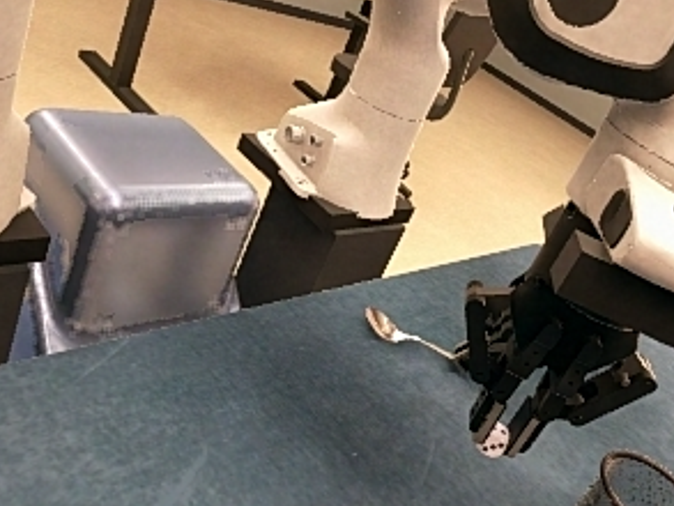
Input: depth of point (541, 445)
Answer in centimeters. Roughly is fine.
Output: 64
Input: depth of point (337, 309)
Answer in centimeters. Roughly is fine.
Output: 71
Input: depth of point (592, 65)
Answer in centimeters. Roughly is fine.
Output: 29
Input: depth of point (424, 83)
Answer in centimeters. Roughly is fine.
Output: 79
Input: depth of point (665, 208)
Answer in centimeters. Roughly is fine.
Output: 29
